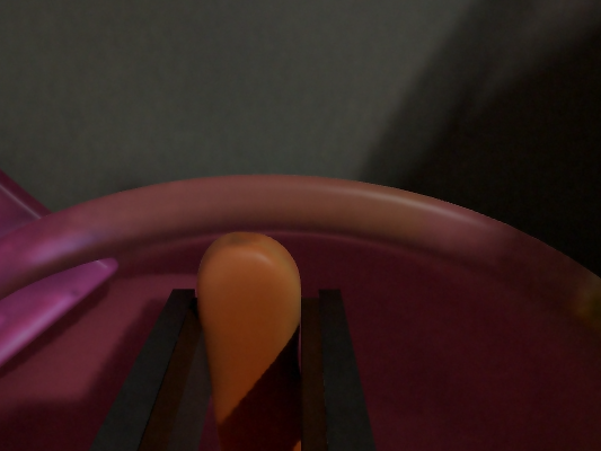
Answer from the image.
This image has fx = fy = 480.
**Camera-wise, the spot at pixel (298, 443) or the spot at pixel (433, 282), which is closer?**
spot at pixel (298, 443)

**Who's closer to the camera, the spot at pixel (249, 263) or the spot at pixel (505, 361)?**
spot at pixel (249, 263)

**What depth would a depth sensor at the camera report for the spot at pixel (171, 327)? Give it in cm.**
7.3

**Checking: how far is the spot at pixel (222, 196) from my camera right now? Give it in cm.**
8.9

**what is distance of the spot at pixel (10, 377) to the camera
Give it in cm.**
14.2

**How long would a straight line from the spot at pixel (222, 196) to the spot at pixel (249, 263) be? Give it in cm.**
2.4

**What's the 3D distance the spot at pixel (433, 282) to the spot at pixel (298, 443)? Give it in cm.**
7.0

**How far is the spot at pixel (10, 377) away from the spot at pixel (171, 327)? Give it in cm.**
10.0

